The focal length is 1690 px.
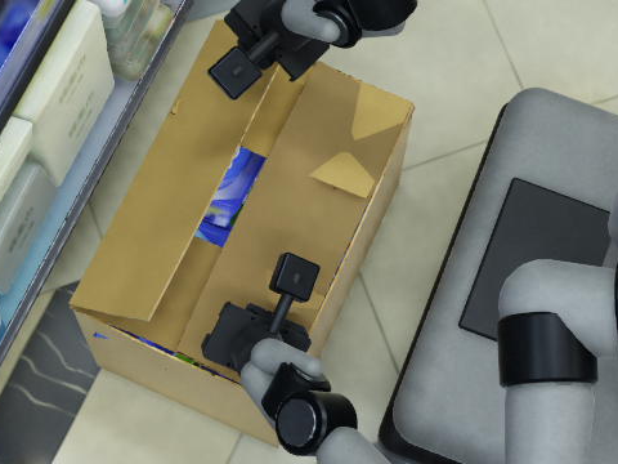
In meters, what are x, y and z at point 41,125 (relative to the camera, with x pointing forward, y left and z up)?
(1.885, 0.298, 0.118)

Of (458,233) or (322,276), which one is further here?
(458,233)

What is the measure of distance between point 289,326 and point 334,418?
0.19 m

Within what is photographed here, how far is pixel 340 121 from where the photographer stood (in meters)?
1.97

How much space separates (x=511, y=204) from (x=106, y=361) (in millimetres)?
538

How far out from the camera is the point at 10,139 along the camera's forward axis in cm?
184.4

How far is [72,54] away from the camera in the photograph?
6.191 ft

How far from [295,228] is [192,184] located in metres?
0.13

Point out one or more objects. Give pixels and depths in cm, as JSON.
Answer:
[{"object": "cream pack", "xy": [57, 83], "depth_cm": 187.6}]

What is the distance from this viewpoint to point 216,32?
78.42 inches

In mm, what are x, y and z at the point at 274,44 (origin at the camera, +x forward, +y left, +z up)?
(1764, 36, 196)

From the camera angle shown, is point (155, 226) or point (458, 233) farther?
point (458, 233)

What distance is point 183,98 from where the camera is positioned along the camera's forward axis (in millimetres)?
1966

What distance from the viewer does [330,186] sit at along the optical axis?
1.95 m

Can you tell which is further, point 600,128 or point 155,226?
point 600,128

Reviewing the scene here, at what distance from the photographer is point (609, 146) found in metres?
2.04

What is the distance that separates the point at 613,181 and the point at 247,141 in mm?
445

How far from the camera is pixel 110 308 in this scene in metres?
1.85
